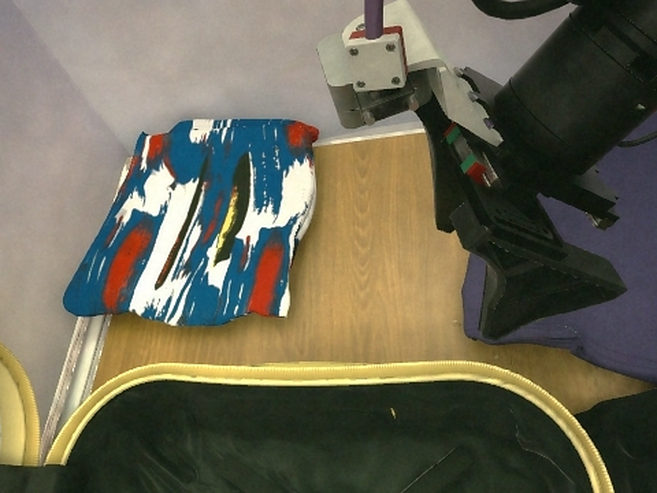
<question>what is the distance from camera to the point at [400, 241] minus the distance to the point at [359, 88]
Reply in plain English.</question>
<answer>It's 0.397 metres farther away.</answer>
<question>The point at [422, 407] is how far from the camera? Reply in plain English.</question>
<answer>It's 0.450 metres away.</answer>
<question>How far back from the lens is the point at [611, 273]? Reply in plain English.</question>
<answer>Estimated at 0.302 metres.</answer>
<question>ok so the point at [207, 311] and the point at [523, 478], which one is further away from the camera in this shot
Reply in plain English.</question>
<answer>The point at [207, 311] is further.</answer>
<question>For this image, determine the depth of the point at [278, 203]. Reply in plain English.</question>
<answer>Roughly 0.663 metres from the viewpoint.</answer>
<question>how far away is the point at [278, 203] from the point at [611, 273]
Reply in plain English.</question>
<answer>~0.413 metres</answer>
